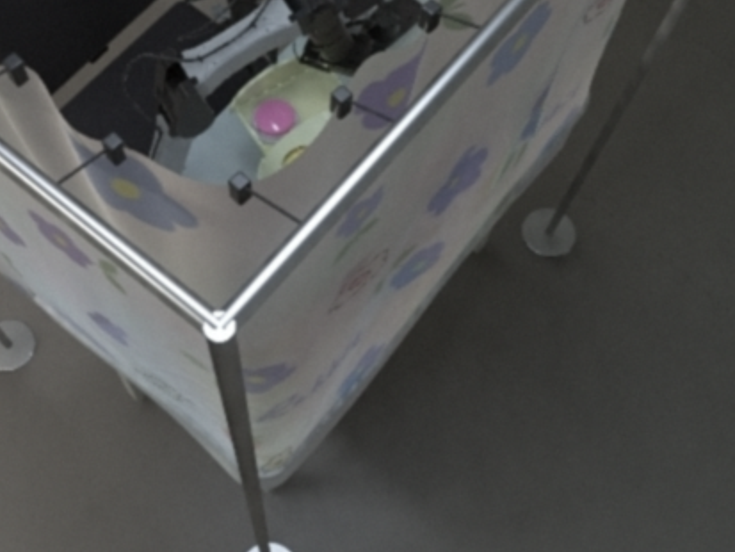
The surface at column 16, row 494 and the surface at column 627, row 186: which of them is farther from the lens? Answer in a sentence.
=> Seen from the camera, of the surface at column 16, row 494 and the surface at column 627, row 186 the further one is the surface at column 627, row 186.
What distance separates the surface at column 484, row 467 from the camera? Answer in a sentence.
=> The distance between the lens and the surface at column 484, row 467 is 253 centimeters.
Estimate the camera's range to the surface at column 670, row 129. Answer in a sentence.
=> Along the camera's viewing axis, the surface at column 670, row 129 is 290 centimeters out.
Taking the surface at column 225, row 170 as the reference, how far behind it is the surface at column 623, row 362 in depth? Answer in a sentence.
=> Behind the surface at column 225, row 170, at a greater camera distance, sits the surface at column 623, row 362, by 70 centimeters.
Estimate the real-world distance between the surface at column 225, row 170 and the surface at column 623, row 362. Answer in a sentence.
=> The straight-line distance between the surface at column 225, row 170 and the surface at column 623, row 362 is 122 centimeters.
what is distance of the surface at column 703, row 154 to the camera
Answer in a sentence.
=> The surface at column 703, row 154 appears at a camera distance of 288 centimeters.
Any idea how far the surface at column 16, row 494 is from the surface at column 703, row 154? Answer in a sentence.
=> The Euclidean distance from the surface at column 16, row 494 to the surface at column 703, row 154 measures 200 centimeters.
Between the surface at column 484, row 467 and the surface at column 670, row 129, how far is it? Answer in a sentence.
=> A string stretched from the surface at column 670, row 129 to the surface at column 484, row 467 would measure 109 centimeters.
